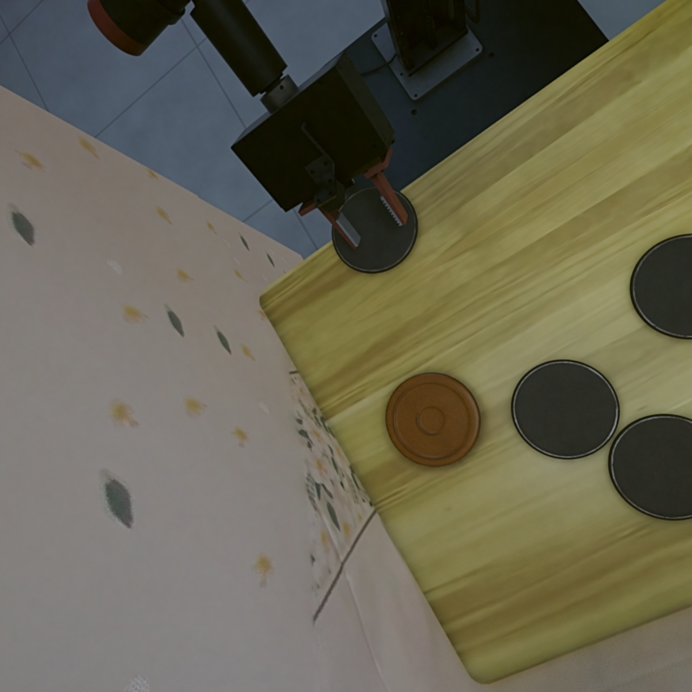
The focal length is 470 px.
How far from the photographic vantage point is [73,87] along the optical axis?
168.8 centimetres

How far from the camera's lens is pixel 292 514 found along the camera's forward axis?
1.272 feet

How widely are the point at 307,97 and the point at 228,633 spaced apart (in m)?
0.425

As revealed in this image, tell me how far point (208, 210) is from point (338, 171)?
288 mm

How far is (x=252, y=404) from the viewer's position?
454 mm

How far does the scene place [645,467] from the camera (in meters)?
0.498

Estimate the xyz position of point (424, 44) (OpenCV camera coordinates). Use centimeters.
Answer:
(16.0, -61.7, 96.0)

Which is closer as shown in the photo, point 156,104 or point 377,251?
point 377,251

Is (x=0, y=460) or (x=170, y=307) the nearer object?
(x=0, y=460)

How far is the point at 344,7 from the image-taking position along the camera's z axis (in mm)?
1401

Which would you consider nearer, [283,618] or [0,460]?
[0,460]

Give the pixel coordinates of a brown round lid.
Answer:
(446, 433)

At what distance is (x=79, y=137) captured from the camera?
46.8cm

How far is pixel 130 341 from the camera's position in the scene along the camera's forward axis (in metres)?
0.355

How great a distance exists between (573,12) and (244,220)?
38.72 inches

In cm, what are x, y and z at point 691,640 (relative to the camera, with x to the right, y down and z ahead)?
(33.2, 28.3, 45.1)

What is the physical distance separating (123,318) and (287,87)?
260 mm

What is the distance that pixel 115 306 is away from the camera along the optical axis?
0.365m

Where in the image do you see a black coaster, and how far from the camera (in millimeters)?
(556,410), 524 millimeters
